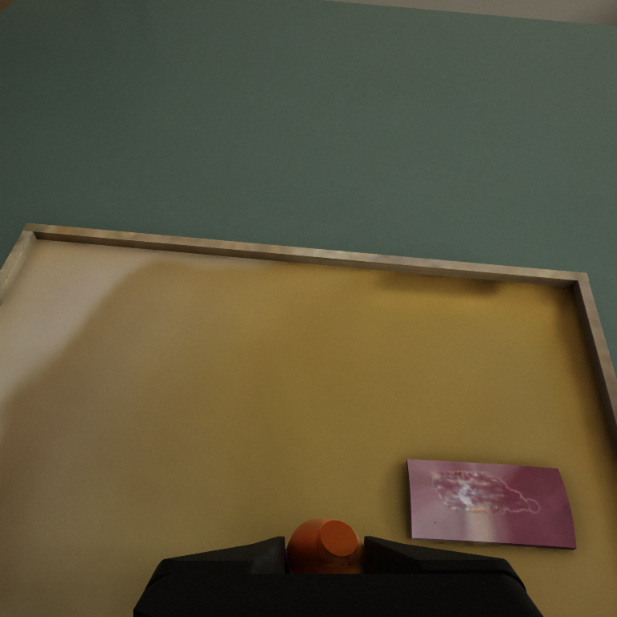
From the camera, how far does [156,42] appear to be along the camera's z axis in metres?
0.582

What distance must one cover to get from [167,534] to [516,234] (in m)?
0.324

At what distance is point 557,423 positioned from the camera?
0.250 meters

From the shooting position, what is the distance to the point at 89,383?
0.840 feet

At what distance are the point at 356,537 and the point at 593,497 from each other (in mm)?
134

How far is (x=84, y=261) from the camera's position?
11.91 inches

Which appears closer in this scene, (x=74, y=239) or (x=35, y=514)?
(x=35, y=514)

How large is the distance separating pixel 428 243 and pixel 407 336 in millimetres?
148

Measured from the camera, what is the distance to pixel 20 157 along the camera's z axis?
0.459 meters

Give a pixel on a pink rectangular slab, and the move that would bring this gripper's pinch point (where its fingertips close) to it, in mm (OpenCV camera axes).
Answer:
(490, 500), offset (68, -3, 43)

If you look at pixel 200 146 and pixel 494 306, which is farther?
pixel 200 146

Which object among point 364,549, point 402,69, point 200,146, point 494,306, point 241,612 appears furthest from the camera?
point 402,69

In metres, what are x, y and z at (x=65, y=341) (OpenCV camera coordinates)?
(-0.119, 0.016, 0.270)

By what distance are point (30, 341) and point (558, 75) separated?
21.42 inches

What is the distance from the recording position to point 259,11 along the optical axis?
0.631m

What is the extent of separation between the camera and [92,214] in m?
0.418

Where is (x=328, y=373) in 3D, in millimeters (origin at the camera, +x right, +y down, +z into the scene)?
(10, 31, 263)

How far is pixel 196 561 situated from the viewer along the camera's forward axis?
10.7cm
